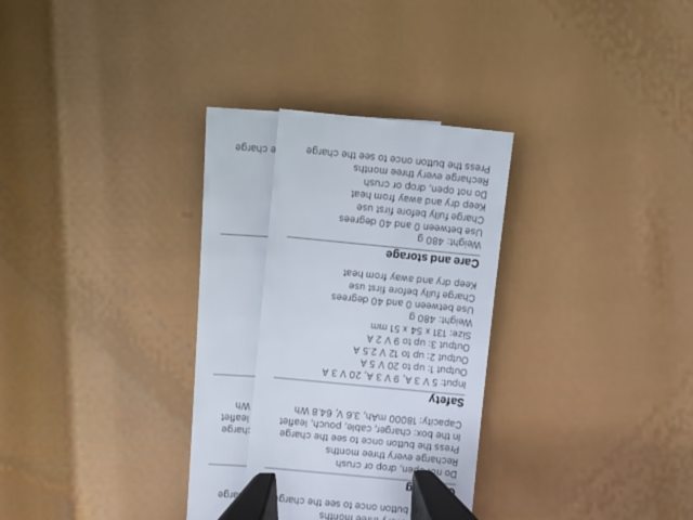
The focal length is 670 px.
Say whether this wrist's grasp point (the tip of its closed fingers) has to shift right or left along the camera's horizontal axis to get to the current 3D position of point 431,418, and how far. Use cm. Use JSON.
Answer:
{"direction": "right", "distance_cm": 1.8}

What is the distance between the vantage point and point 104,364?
0.141m

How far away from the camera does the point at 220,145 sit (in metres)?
0.137

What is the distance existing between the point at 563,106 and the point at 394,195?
42mm

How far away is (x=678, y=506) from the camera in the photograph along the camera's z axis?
0.144 meters

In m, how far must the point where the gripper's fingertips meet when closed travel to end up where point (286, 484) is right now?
0.033

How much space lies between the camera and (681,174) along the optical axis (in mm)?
143

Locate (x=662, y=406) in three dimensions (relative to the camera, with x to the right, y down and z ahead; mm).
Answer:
(68, 31, 144)

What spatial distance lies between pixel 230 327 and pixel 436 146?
5.7cm

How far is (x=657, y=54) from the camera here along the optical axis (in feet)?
0.469

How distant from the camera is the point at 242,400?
0.459 feet

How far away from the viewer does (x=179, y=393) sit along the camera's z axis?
0.141 meters

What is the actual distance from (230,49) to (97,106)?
0.099ft

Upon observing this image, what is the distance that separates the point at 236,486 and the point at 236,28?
0.315 feet

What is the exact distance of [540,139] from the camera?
142mm

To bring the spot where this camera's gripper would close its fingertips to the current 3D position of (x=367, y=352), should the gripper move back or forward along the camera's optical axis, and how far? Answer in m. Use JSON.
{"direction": "forward", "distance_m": 0.030}

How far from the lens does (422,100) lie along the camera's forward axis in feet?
0.465

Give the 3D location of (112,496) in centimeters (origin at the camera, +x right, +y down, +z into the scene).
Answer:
(-4.9, 5.0, 14.1)

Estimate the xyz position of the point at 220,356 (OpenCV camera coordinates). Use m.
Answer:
(-0.026, 0.020, 0.140)

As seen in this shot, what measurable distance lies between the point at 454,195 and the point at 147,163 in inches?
2.53

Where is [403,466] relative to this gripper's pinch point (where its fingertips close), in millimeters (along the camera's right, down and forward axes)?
(12, 4, 31)

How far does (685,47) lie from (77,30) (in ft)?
0.422
